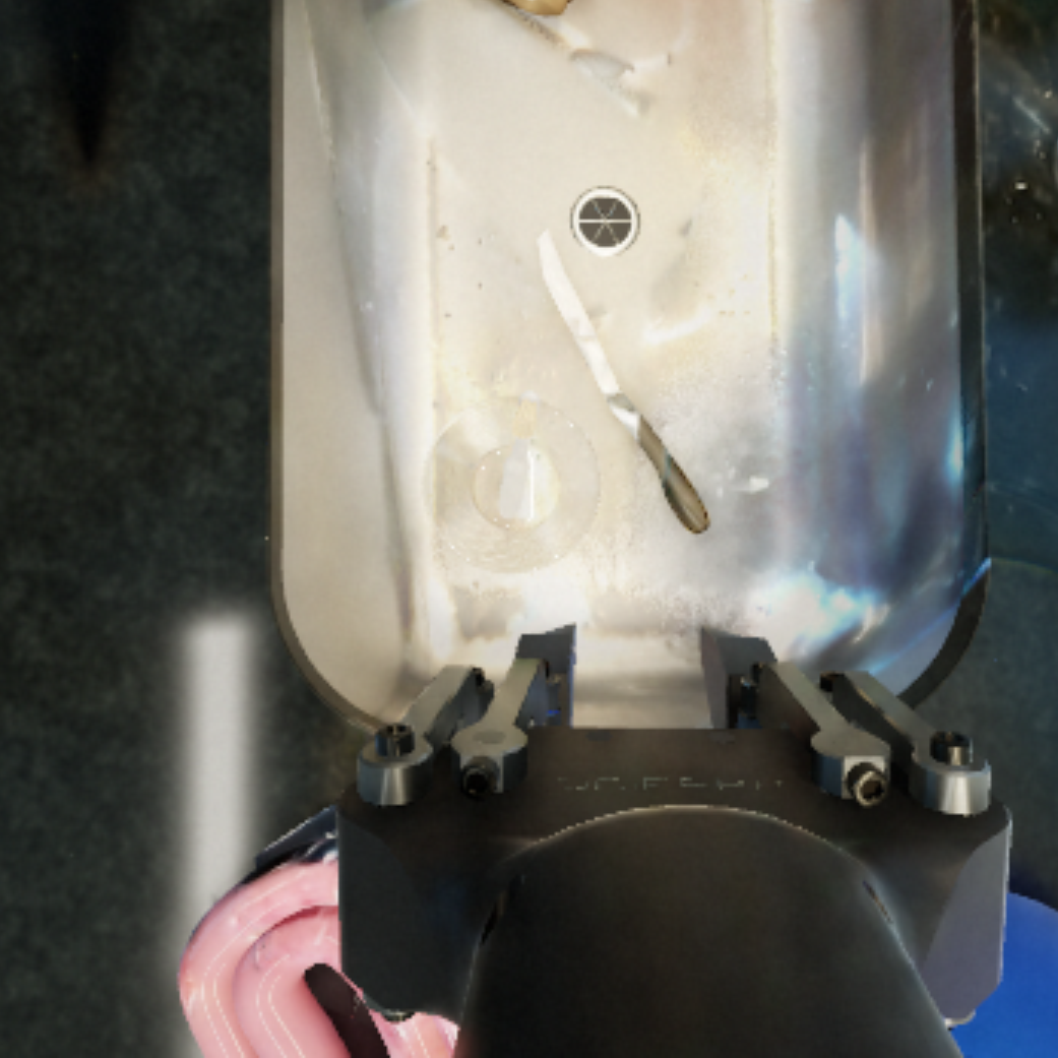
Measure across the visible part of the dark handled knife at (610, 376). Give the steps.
Actual size ≈ 20.5 cm
Edge pixels: (539, 251), (701, 533)
Size in the image = sqrt((701 - 539)^2 + (533 - 251)^2) = 325 px
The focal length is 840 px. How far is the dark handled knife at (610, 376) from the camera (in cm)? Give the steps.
Depth = focal length * actual size / size in the image = 840 * 20.5 / 325 = 53.0 cm
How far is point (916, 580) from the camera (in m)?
0.465
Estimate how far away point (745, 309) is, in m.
0.544
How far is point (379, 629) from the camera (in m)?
0.489
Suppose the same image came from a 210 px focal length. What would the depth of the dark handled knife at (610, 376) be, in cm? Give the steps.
Depth = focal length * actual size / size in the image = 210 * 20.5 / 325 = 13.2 cm
